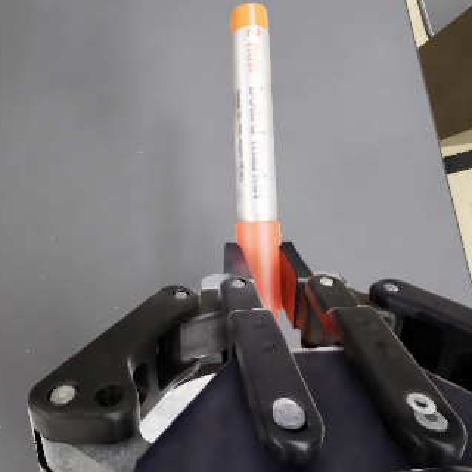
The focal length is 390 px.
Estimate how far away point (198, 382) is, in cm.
25.8
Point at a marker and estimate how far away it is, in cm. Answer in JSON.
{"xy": [257, 157], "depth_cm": 16.3}
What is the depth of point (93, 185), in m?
0.27
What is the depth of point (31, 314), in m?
0.27
